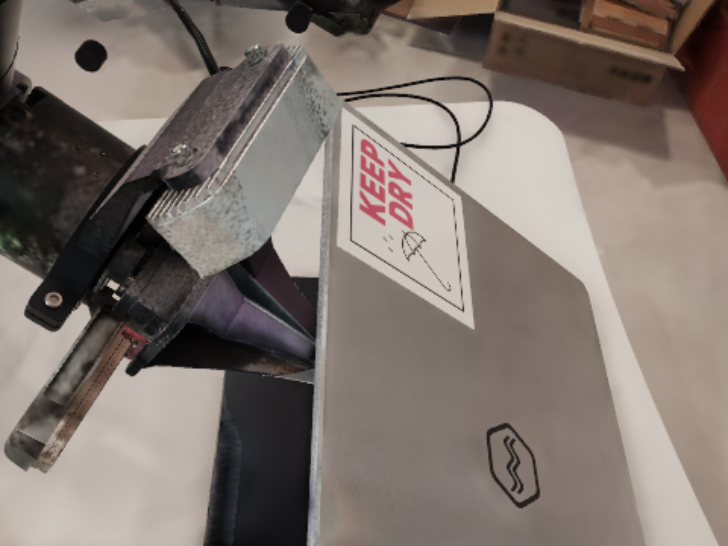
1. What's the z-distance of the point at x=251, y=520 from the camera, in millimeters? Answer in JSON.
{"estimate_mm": 391}
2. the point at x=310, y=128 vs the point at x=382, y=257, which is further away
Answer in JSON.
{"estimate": "point at x=382, y=257"}
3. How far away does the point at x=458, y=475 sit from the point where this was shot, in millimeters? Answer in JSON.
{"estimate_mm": 306}
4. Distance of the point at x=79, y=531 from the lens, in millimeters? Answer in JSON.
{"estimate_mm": 399}
